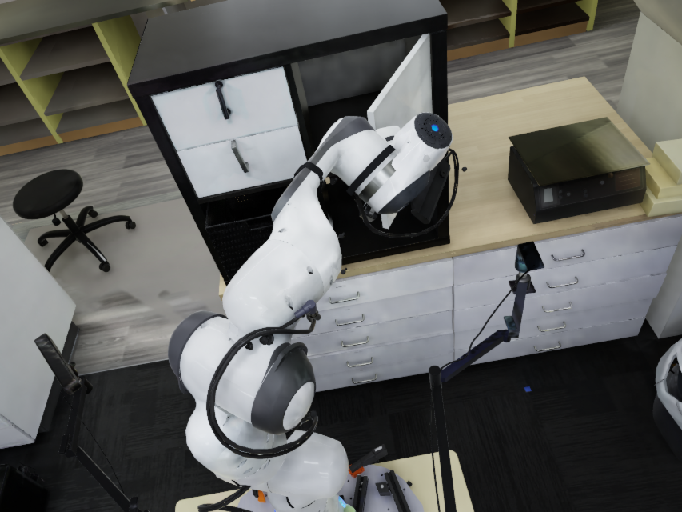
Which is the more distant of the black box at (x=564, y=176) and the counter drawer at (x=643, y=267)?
the counter drawer
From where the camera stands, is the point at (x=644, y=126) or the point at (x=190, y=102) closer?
the point at (x=190, y=102)
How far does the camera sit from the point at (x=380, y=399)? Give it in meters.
2.38 m
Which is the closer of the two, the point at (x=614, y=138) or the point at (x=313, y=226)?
the point at (x=313, y=226)
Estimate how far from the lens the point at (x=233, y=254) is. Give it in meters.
1.58 m
